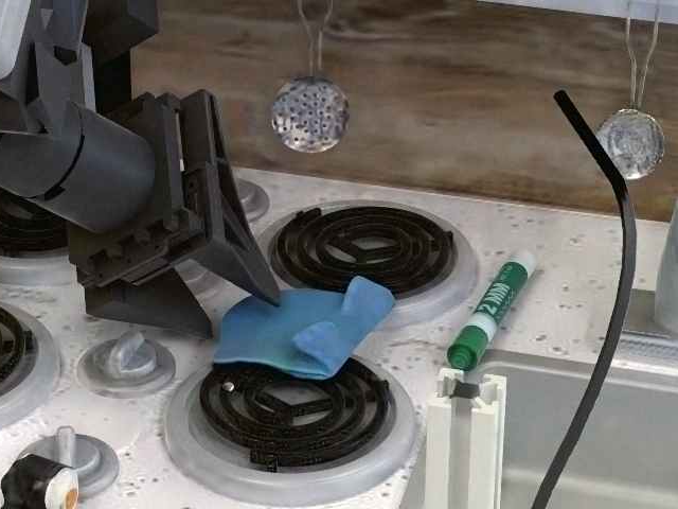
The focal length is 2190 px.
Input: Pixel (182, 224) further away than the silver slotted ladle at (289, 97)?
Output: no
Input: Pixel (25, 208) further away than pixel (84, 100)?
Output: yes
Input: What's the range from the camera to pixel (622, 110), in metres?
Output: 1.28 m
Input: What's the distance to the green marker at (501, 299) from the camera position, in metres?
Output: 1.25 m
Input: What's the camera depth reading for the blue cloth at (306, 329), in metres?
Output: 1.18 m
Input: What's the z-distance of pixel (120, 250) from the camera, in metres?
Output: 1.16 m
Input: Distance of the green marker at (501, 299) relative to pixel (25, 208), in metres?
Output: 0.31 m
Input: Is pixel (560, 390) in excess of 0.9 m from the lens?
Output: yes
